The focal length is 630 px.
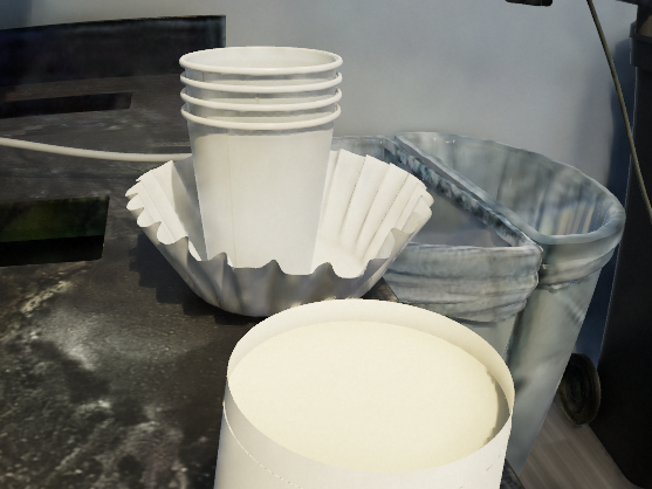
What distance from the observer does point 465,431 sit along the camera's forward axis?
0.403 ft

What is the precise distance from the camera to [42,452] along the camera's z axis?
0.783ft

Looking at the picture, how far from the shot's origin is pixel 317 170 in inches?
13.13

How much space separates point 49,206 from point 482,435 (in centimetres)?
47.3

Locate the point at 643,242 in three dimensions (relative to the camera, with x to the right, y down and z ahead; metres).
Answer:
(0.691, -0.006, 1.264)

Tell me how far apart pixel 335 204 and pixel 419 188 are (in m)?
0.082

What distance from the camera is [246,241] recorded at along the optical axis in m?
0.336

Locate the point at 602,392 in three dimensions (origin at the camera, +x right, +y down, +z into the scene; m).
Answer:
(0.691, 0.358, 1.446)

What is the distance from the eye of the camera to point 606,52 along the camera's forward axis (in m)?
0.436

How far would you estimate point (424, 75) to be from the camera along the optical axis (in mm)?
1222

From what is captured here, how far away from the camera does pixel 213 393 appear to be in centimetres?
28.7

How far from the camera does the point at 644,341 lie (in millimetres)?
1269

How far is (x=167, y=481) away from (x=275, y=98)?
0.181m

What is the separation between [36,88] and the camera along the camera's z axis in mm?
972

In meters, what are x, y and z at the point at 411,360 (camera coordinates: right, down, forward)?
(0.020, 0.027, 0.145)

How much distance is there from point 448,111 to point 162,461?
1134mm
